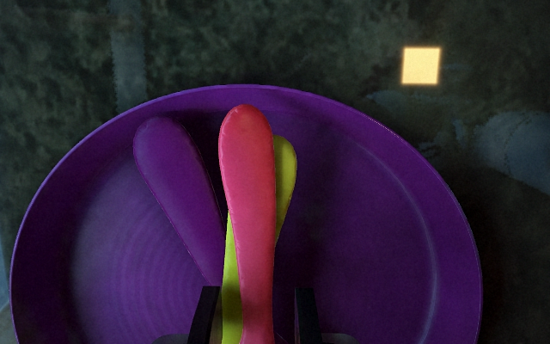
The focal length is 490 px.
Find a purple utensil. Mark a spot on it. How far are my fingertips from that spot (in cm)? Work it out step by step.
Where the fingertips would meet: pixel (259, 308), depth: about 18.6 cm
Purple utensil: pixel (177, 186), depth: about 18.2 cm
Forward = object depth - fingertip depth = 18.2 - 18.6 = -0.4 cm
Right of the fingertips: about -3.0 cm
Down from the fingertips: about -4.7 cm
Total distance = sqrt(forward^2 + right^2 + down^2) = sqrt((-0.4)^2 + (-3.0)^2 + (-4.7)^2) = 5.6 cm
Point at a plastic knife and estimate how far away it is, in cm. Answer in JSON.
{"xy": [259, 213], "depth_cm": 17.2}
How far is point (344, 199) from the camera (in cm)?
20.0
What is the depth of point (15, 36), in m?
0.18
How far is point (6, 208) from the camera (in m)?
0.20
